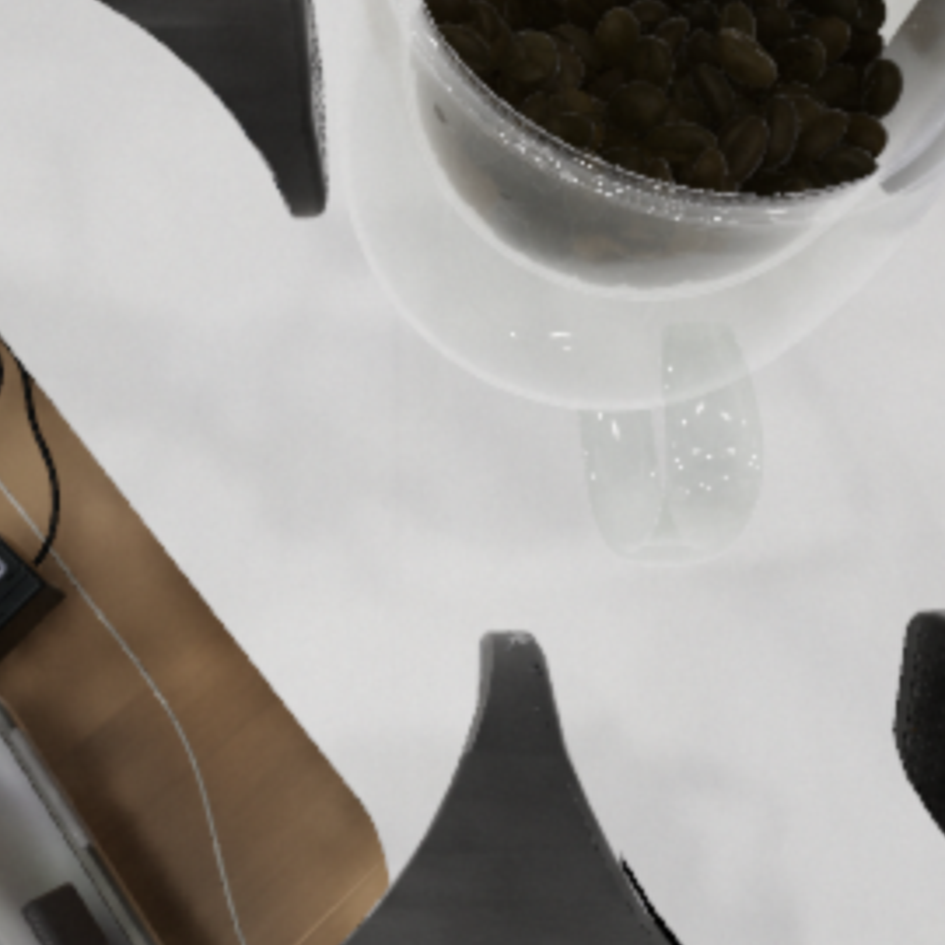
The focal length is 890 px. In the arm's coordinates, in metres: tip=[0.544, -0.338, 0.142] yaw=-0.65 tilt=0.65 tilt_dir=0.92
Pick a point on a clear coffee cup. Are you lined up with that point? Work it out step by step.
Clear coffee cup: pixel (687, 334)
Where the gripper would land if lowered straight down: (517, 730)
Gap right in the image ≈ -0.001 m
Gap up in the image ≈ 0.043 m
Image right, in the arm's axes = (cos(yaw), sin(yaw)) = (cos(-0.65), sin(-0.65)) = (0.796, -0.605)
Image up, in the arm's axes = (-sin(yaw), cos(yaw)) = (0.605, 0.796)
Move = gap right × image right + gap up × image up = -0.001 × (0.796, -0.605) + 0.043 × (0.605, 0.796) = (0.025, 0.035) m
New position = tip + move = (0.544, -0.338) + (0.025, 0.035) = (0.569, -0.303) m
Length of the move = √(0.025² + 0.035²) = 0.043 m
Lined up (within 0.02 m)? 0.043 ≥ 0.02, so no
